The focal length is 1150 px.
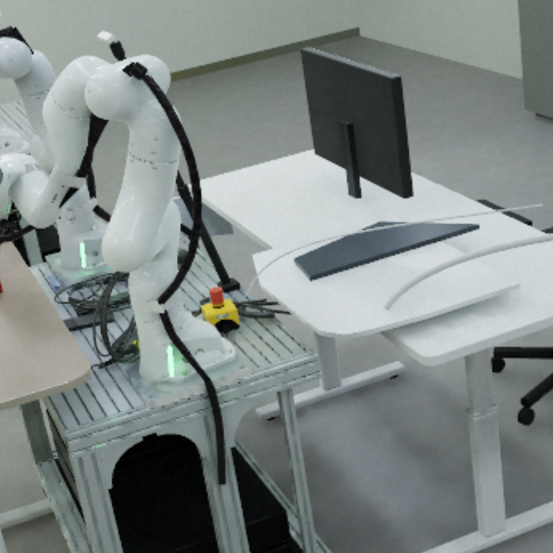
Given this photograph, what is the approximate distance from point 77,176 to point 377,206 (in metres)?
1.151

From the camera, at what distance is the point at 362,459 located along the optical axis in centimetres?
364.6

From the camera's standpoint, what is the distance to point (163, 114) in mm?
2359

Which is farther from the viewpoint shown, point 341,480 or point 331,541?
point 341,480

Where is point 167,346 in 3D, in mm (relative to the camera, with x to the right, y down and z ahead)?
(-244, 155, 2561)

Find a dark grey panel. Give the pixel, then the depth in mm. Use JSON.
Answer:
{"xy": [387, 238], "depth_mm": 3019}

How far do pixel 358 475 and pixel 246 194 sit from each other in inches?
37.57

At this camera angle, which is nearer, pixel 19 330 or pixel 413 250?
pixel 19 330

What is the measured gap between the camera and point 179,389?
8.355 ft

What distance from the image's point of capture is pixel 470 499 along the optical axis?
3.373 meters

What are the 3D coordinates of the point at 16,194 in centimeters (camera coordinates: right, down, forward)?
(-58.5, -18.5, 257.3)

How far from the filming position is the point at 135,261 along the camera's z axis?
241.9cm

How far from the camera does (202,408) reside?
101.29 inches

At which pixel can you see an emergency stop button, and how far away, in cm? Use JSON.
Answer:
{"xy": [221, 314], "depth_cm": 280.9}

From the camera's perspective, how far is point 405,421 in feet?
12.541

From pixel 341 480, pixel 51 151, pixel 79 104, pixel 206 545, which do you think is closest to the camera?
pixel 79 104

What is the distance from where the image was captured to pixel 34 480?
12.476ft

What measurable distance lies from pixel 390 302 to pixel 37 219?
822 mm

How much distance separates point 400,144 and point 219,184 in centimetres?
83.6
